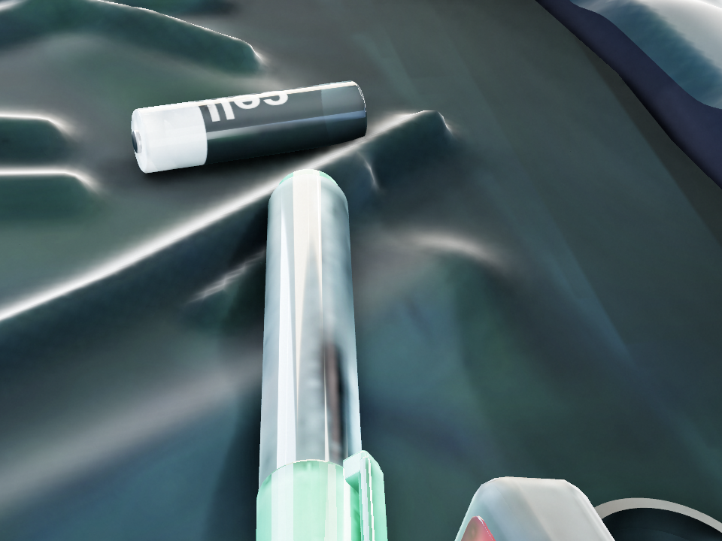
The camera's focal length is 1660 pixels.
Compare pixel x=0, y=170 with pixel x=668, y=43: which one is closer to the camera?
Pixel x=668, y=43
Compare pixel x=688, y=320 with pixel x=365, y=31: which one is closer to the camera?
Pixel x=688, y=320
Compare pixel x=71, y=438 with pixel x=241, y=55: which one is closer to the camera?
Pixel x=71, y=438
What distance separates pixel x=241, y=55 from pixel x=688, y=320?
13.2 cm
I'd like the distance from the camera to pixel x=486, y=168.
37.2 cm
